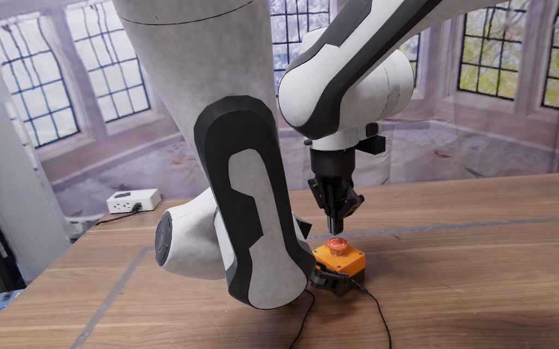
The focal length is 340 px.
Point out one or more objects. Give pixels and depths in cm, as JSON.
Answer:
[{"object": "white power outlet box", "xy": [149, 197], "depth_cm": 101.4}]

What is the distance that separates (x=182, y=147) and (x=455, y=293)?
0.800 metres

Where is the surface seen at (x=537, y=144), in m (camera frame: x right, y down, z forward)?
(0.756, -0.087, 0.983)

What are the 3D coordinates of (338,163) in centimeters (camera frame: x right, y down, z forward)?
(9.3, -1.8, 53.2)

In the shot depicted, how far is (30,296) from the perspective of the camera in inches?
27.88

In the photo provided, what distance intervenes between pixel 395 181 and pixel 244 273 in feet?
2.723

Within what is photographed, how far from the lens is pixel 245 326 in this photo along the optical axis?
58.0 cm

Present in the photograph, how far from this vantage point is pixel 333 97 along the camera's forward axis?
35.0cm

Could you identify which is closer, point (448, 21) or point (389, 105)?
point (389, 105)

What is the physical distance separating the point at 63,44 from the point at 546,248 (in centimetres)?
126.3

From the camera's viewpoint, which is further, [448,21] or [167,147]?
[167,147]

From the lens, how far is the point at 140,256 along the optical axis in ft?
2.658

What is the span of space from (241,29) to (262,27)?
0.069 feet

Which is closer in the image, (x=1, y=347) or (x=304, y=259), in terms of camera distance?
(x=304, y=259)

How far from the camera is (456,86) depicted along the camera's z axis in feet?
3.035

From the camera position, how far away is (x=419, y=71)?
2.984ft

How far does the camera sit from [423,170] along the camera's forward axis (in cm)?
102.1

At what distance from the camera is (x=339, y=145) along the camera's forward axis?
0.515 m
